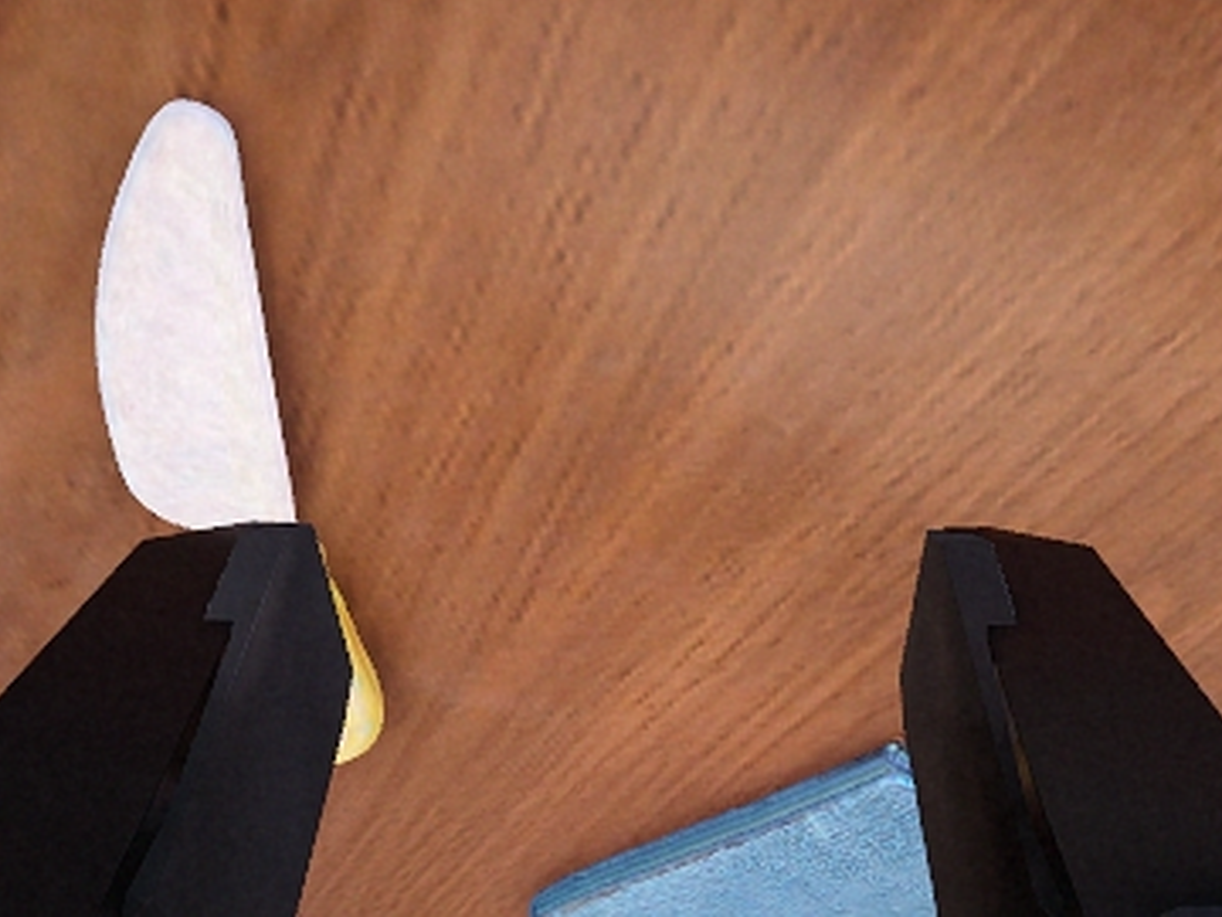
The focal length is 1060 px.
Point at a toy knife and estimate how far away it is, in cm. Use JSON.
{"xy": [184, 382], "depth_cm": 15.5}
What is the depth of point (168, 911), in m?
0.061
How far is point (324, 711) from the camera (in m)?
0.088
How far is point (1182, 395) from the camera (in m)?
0.159
